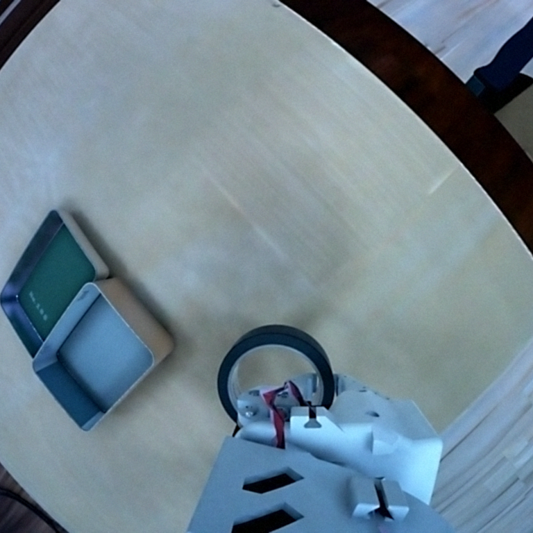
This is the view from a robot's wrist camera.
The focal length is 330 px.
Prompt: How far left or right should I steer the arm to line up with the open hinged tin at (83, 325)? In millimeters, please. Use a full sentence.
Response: With respect to the gripper tips, the lateral displacement of the open hinged tin at (83, 325) is 186 millimeters left.

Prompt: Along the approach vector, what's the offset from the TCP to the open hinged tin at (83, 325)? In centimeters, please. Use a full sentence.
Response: The along-axis distance from the fingertips to the open hinged tin at (83, 325) works out to 5.1 centimeters.

